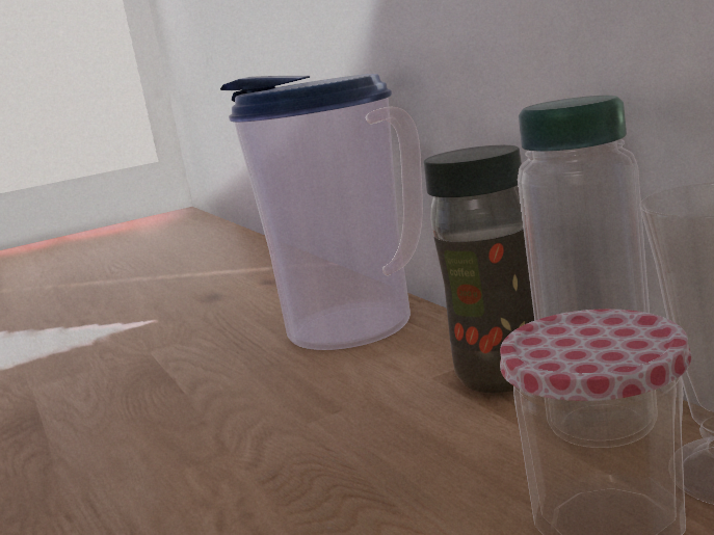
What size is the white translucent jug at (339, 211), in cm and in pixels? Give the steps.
Actual size ≈ 19.8 cm
Edge pixels: (323, 111), (361, 345)
Size in pixels = sqrt((361 - 323)^2 + (345 - 111)^2) = 237 px
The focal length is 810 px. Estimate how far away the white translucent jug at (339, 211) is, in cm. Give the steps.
Distance from the camera = focal length * actual size / size in pixels = 810 * 19.8 / 237 = 67.7 cm
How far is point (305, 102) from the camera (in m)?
0.623
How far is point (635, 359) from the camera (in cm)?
35.1
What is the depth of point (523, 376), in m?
0.355
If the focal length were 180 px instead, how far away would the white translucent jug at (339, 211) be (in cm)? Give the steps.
Distance from the camera = focal length * actual size / size in pixels = 180 * 19.8 / 237 = 15.0 cm
